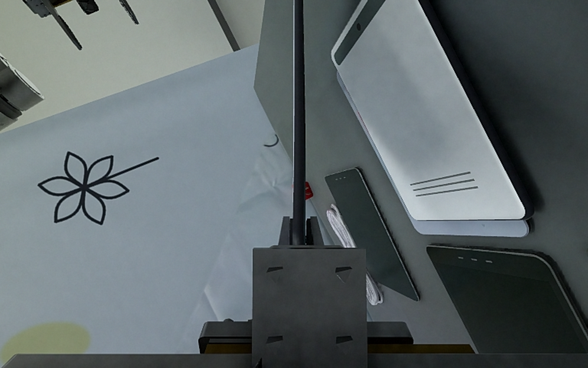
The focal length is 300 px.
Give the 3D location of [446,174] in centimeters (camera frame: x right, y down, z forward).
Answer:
(12.3, -0.8, 24.3)

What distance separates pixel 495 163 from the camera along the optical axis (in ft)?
0.65

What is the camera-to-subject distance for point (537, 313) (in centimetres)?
23.3

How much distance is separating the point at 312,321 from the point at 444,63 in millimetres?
195

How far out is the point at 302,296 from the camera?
0.235ft

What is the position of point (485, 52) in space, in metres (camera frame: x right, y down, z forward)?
(0.118, -0.081, 0.187)

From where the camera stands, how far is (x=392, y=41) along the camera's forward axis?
0.23 m

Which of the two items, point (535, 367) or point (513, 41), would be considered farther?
point (513, 41)

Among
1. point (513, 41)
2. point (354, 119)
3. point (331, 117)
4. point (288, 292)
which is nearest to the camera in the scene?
point (288, 292)

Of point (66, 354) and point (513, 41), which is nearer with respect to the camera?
point (66, 354)

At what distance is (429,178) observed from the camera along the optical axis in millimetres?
265

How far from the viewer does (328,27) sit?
0.33m

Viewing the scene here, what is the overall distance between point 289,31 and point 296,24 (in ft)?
0.81

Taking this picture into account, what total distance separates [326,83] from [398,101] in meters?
0.15

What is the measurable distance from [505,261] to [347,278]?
0.23 m

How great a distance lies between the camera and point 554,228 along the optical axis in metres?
0.20

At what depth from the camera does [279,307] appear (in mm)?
71

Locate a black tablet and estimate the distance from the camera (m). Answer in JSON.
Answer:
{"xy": [366, 234], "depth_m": 0.467}
